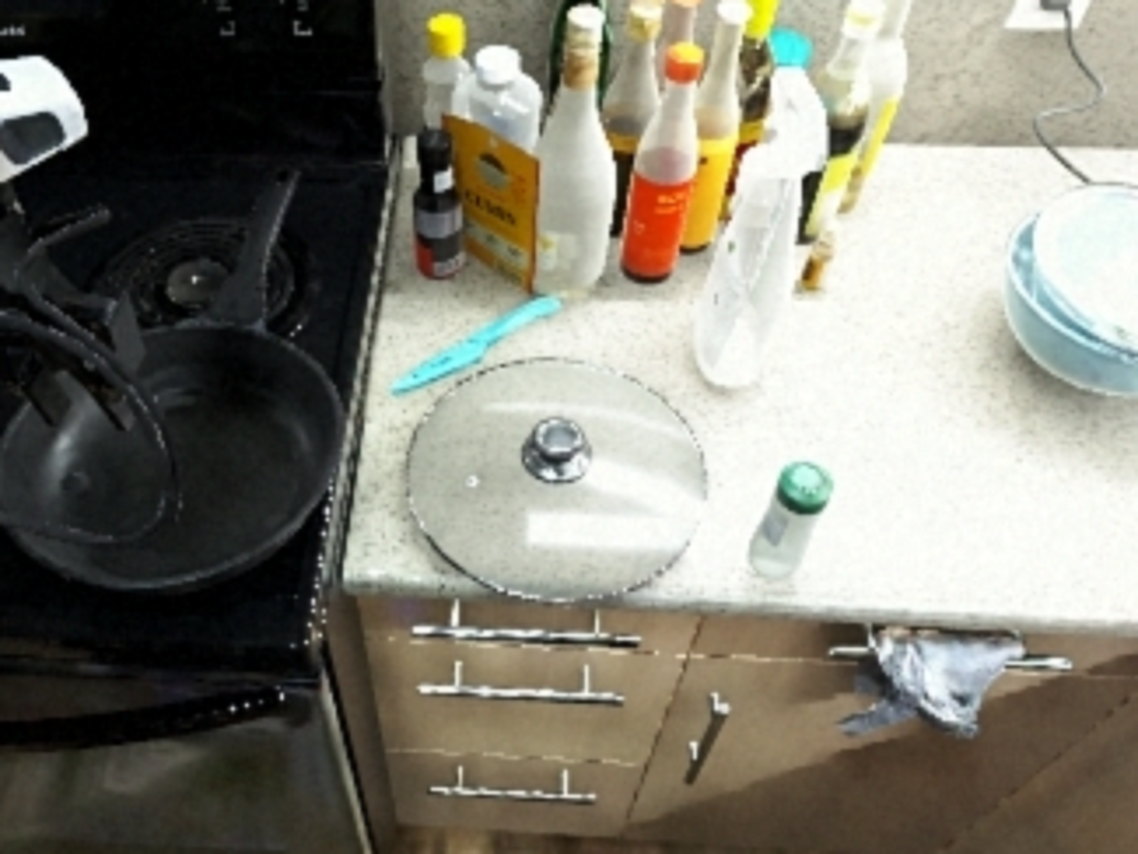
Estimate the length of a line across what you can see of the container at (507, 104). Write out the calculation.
Real span ≈ 8.2 cm
Edges: (462, 80), (538, 120)
Apparent span = √((538 − 462)² + (120 − 80)²) = 86 px
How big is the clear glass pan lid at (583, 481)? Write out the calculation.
Real span ≈ 26.2 cm
Edges: (406, 481), (706, 481)
Apparent span = 706 − 406 = 300 px
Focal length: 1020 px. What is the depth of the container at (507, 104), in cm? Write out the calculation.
Depth = focal length × real span ÷ apparent span = 1020 × 8.2 ÷ 86 = 97.3 cm
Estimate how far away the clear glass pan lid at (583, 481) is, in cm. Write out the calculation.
Depth = focal length × real span ÷ apparent span = 1020 × 26.2 ÷ 300 = 89.1 cm
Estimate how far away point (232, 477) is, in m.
0.835
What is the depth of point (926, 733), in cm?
108.7
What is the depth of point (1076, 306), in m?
0.858
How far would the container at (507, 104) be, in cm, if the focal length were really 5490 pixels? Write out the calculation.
Depth = focal length × real span ÷ apparent span = 5490 × 8.2 ÷ 86 = 523.5 cm
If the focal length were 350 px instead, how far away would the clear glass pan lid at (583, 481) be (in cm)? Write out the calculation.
Depth = focal length × real span ÷ apparent span = 350 × 26.2 ÷ 300 = 30.6 cm
